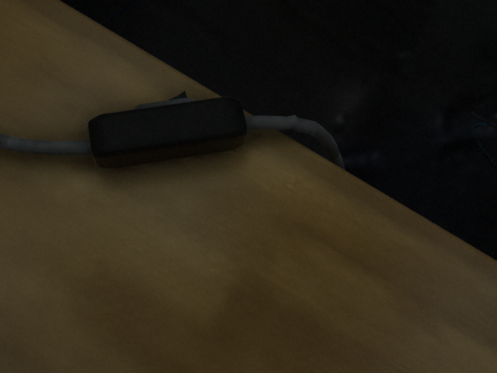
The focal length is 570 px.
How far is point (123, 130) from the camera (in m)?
0.227
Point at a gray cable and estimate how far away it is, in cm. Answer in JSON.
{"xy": [309, 128], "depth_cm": 25.0}
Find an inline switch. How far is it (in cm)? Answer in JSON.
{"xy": [197, 128], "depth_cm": 22.9}
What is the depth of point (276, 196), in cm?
24.6
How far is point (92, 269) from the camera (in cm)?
23.2
